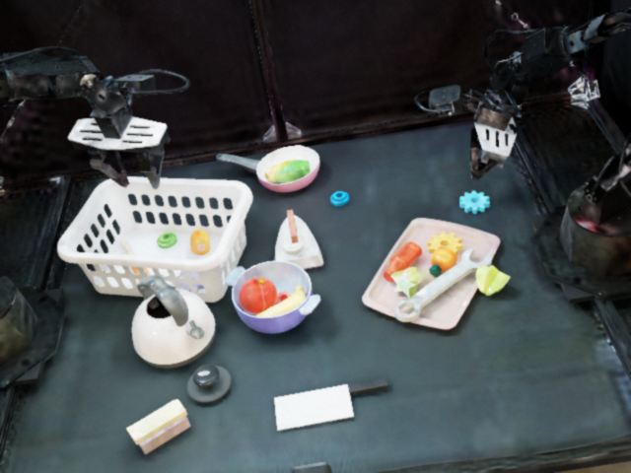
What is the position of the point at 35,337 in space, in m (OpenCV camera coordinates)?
(-0.421, 0.152, 1.124)

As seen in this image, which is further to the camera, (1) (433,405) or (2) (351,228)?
(2) (351,228)

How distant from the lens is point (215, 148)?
57.65 inches

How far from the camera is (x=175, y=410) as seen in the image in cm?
98.4

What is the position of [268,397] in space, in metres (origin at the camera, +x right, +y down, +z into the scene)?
(-0.064, 0.220, 1.019)

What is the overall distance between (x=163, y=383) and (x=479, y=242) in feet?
1.749

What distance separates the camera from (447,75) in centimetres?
141.5

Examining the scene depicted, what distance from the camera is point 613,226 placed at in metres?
1.039

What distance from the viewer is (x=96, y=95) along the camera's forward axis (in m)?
1.019

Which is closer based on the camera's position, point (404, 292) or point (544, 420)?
point (544, 420)

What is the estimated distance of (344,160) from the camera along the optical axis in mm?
1410

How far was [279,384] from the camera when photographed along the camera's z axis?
1.033 m

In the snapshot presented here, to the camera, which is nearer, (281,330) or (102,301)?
(281,330)

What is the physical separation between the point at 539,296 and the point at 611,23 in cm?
39.7

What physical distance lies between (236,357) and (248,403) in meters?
0.087

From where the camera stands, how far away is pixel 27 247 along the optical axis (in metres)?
1.338

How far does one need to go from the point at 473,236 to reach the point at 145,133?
0.534 meters
